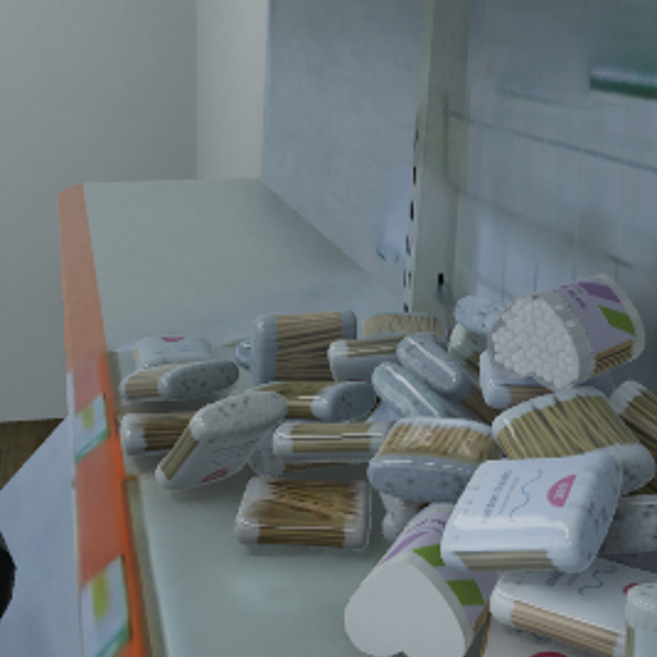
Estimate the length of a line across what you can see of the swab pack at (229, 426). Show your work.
True size ≈ 8.1 cm
Opposite edges: (179, 489), (259, 391)
Apparent size = √((259 - 179)² + (489 - 391)²) = 127 px
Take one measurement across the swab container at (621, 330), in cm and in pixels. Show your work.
True size ≈ 5.4 cm
Opposite edges: (583, 278), (621, 363)
Apparent size = √((621 - 583)² + (363 - 278)²) = 93 px
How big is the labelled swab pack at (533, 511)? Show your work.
True size ≈ 7.6 cm
Opposite edges: (452, 511), (614, 511)
Apparent size = 614 - 452 = 162 px
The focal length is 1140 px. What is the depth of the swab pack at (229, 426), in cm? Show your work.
Depth = focal length · true size / apparent size = 1140 · 8.1 / 127 = 72.7 cm
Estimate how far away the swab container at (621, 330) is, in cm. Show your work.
Depth = focal length · true size / apparent size = 1140 · 5.4 / 93 = 66.2 cm
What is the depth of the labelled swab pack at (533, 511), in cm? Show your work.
Depth = focal length · true size / apparent size = 1140 · 7.6 / 162 = 53.5 cm
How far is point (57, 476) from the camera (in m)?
1.327
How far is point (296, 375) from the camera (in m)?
0.810
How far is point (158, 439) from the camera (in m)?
0.742
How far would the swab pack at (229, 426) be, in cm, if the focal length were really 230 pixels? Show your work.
Depth = focal length · true size / apparent size = 230 · 8.1 / 127 = 14.7 cm
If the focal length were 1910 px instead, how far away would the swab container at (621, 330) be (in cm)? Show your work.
Depth = focal length · true size / apparent size = 1910 · 5.4 / 93 = 110.9 cm
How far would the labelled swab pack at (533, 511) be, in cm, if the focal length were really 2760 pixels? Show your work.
Depth = focal length · true size / apparent size = 2760 · 7.6 / 162 = 129.5 cm
